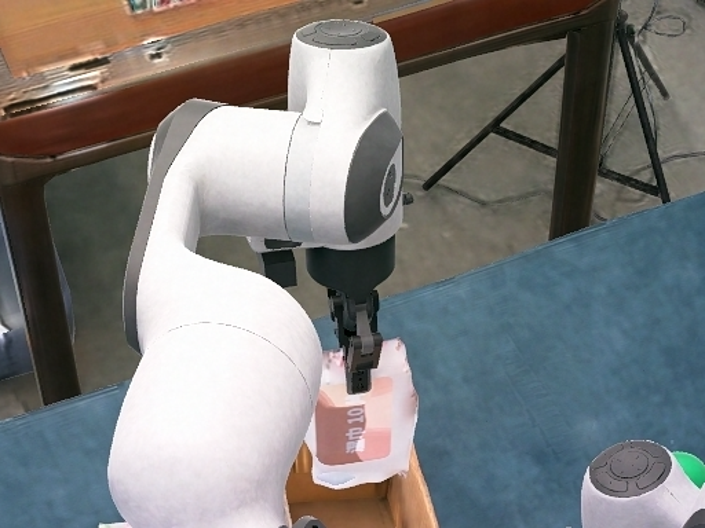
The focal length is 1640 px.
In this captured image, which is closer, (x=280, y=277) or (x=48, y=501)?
(x=280, y=277)

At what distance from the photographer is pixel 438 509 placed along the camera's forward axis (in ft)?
5.735

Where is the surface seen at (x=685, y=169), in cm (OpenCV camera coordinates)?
(64.9, -18.4, 319.5)

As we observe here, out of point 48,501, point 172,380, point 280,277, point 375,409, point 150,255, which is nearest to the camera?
point 172,380

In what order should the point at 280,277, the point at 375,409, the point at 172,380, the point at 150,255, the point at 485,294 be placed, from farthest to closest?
1. the point at 485,294
2. the point at 375,409
3. the point at 280,277
4. the point at 150,255
5. the point at 172,380

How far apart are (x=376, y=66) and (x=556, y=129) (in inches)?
82.68

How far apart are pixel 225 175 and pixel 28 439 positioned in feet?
2.414

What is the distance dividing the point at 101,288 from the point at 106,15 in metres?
0.764

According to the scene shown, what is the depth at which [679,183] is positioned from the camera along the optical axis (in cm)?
316.8

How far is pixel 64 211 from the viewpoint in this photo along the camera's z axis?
122.50 inches

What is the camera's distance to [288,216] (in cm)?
117.8

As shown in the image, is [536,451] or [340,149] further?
[536,451]

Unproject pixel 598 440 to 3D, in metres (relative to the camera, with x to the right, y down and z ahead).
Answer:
(0.272, 0.196, 1.811)

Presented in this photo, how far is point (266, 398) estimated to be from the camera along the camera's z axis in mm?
942

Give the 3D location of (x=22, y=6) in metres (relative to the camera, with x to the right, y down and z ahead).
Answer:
(-0.473, -0.370, 2.347)

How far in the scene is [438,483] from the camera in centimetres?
177.1

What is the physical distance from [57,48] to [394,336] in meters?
0.703

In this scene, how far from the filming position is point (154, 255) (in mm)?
1072

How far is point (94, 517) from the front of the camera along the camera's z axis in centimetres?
173.9

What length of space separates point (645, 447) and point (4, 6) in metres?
1.335

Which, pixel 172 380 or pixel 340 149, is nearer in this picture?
pixel 172 380

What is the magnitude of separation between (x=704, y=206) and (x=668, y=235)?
0.073 metres

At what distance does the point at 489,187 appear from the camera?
3159 millimetres
